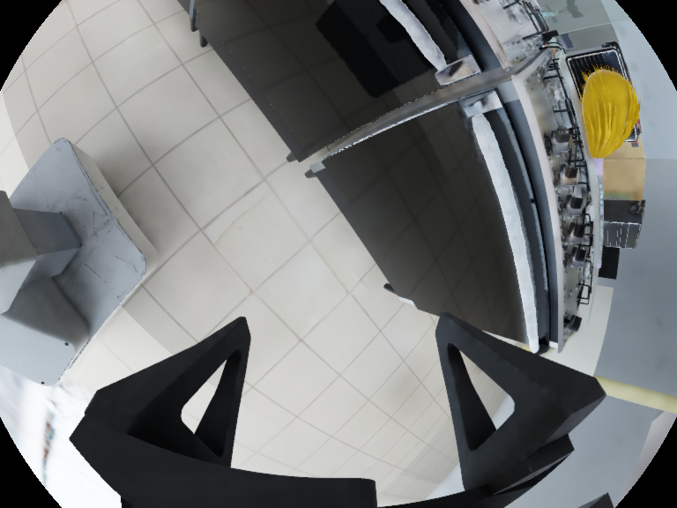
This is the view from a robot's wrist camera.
Work out how far the point at (550, 194) is from the camera's viewpoint. I need it in cm. about 30.4 centimeters
Work out how far the yellow feather duster located at (601, 137) is from the camera's viewpoint. I need it in cm. about 27.5 centimeters
Work out how far the point at (391, 242) is from the camera's viewpoint. I need it in cm. about 81.0 centimeters
Work out how far the point at (351, 163) is from the camera's viewpoint. I need it in cm. about 66.6 centimeters
Work out how far the point at (329, 61) is from the camera's viewpoint. I need it in cm. about 41.5 centimeters
Work out how far the point at (544, 112) is from the camera's viewpoint. I need it in cm. about 27.1 centimeters
